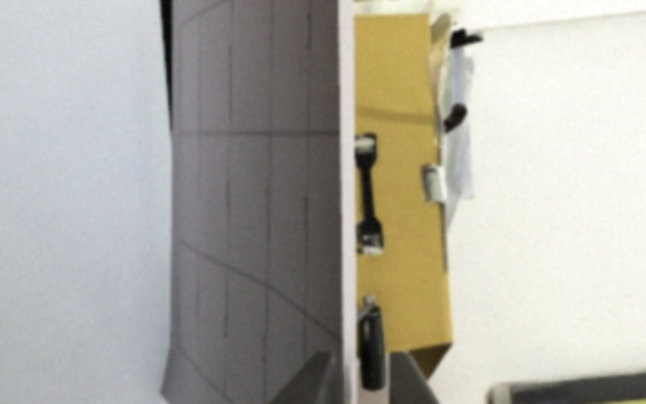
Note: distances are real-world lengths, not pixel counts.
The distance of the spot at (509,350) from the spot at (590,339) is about 0.138 meters.
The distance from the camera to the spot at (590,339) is 0.871 meters.
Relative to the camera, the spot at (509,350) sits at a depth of 0.893 meters.
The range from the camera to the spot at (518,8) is 0.758 meters.
